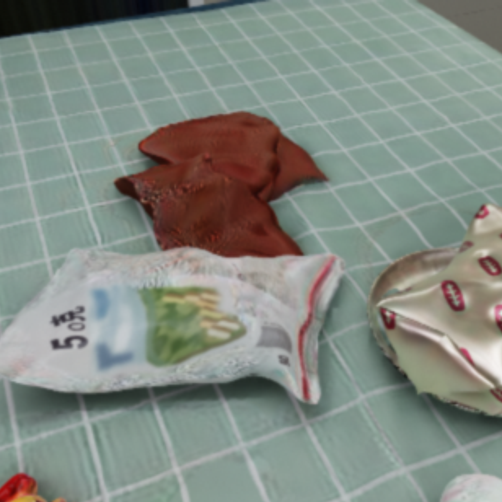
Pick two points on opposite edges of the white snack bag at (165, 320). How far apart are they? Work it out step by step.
Real size ≈ 18.2 cm
Opposite edges: (18, 314), (320, 328)
Size in the image = √((320 − 18)² + (328 − 314)²) = 302 px
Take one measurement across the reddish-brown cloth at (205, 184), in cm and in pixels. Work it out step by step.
Real size ≈ 16.1 cm
Opposite edges: (114, 184), (312, 184)
Size in the image = 312 − 114 = 198 px
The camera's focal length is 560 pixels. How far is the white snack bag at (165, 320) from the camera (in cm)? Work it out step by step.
Distance from the camera = focal length × real size / size in the image = 560 × 18.2 / 302 = 33.7 cm
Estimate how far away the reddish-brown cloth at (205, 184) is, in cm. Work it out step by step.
Distance from the camera = focal length × real size / size in the image = 560 × 16.1 / 198 = 45.5 cm
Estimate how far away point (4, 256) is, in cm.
40.7
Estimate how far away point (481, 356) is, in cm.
28.9
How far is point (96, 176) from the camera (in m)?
0.471
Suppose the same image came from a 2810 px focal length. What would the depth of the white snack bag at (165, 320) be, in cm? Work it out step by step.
Distance from the camera = focal length × real size / size in the image = 2810 × 18.2 / 302 = 169.3 cm
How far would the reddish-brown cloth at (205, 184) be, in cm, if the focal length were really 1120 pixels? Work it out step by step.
Distance from the camera = focal length × real size / size in the image = 1120 × 16.1 / 198 = 91.1 cm
